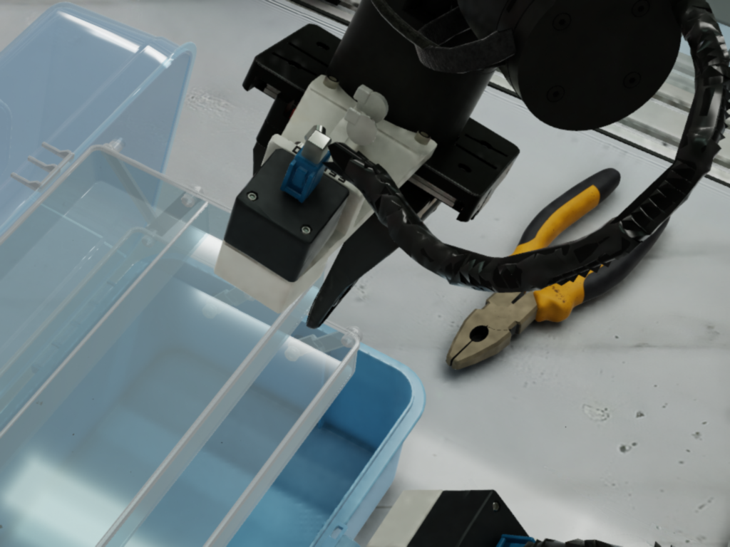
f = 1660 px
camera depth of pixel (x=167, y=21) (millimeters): 1001
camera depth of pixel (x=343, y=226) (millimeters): 577
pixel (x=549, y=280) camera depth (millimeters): 465
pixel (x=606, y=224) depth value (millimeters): 458
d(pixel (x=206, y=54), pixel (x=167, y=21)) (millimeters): 37
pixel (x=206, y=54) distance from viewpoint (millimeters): 985
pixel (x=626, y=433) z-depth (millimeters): 831
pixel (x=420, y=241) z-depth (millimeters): 496
